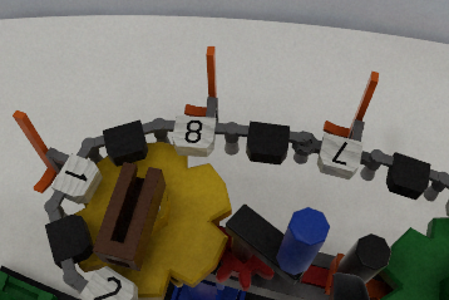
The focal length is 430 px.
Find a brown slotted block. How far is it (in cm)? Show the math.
Pixel: (129, 201)
Opposite edges: (106, 207), (154, 222)
Size in the image = sqrt((154 - 106)**2 + (222 - 207)**2) = 50 px
Actual size ~ 2.3 cm
Depth = focal length * actual size / size in the image = 430 * 2.3 / 50 = 19.8 cm
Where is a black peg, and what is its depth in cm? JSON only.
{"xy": [365, 259], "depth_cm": 17.4}
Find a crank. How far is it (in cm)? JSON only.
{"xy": [306, 232], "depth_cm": 14.4}
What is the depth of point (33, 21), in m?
0.512
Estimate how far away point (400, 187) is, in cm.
21.5
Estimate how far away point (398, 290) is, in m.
0.195
